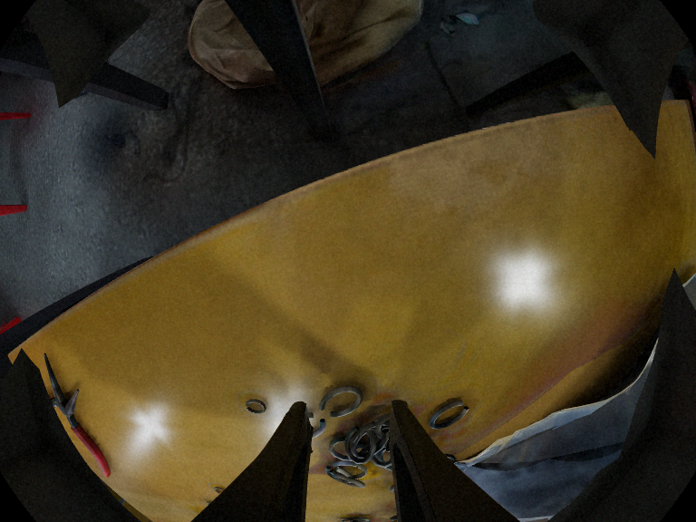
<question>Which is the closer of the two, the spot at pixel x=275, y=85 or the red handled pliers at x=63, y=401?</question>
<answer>The red handled pliers at x=63, y=401.</answer>
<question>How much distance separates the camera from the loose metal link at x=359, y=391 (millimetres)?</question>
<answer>Approx. 99 mm.</answer>
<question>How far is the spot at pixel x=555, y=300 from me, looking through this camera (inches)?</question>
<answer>Approx. 3.8 in.</answer>
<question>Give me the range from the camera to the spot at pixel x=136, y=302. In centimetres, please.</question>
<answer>Approx. 9.0 cm.</answer>
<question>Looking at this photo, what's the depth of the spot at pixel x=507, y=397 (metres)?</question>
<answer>Approx. 0.108 m.</answer>
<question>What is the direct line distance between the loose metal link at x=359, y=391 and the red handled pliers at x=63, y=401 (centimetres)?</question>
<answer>Approx. 20.3 cm.</answer>
